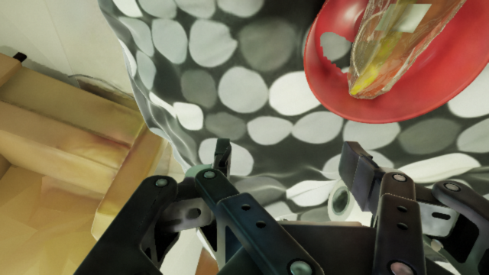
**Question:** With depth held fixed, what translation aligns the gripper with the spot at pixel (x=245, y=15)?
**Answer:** 2.0 cm left and 7.0 cm up

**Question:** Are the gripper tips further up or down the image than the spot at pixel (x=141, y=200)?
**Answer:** up

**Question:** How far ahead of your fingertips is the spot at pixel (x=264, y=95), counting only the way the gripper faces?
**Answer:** approx. 12.2 cm

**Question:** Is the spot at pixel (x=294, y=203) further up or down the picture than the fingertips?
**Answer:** down

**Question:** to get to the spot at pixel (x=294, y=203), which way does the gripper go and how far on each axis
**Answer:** 5.8 cm right, 19.8 cm down and 20.8 cm forward

